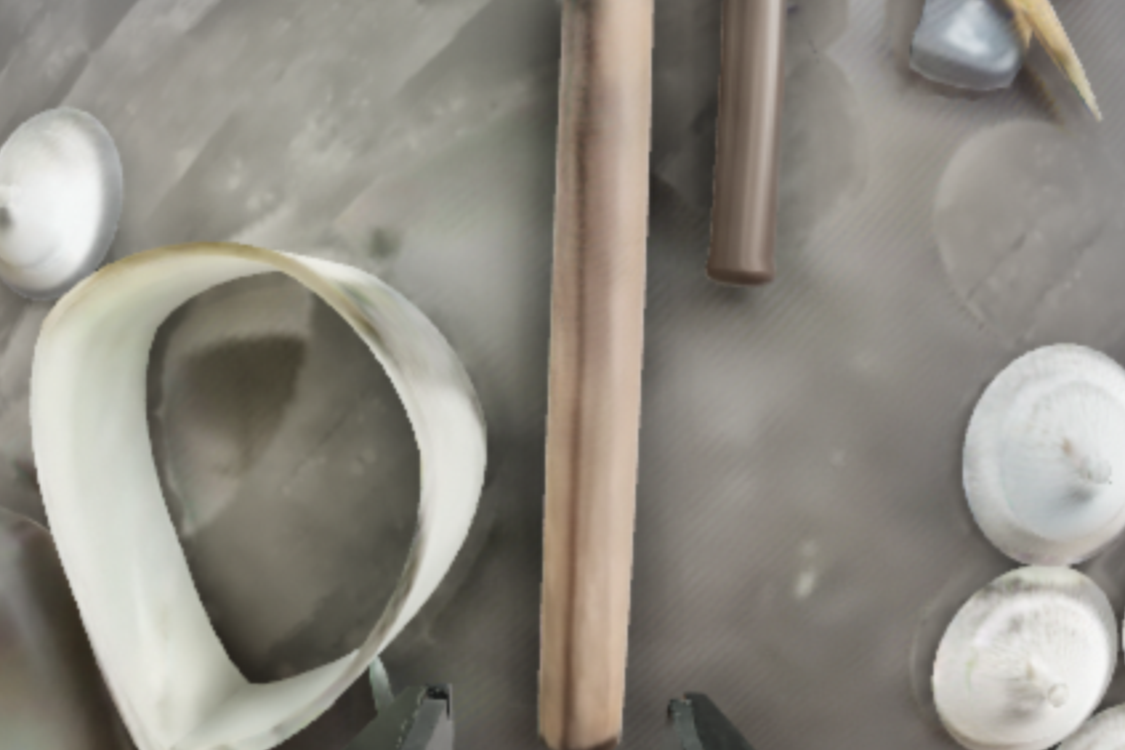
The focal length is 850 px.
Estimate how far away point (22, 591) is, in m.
0.10
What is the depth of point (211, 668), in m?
0.11
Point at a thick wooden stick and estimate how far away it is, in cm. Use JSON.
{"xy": [589, 269], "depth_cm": 9.5}
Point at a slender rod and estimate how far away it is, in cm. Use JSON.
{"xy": [746, 73], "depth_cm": 9.3}
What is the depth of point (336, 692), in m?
0.09
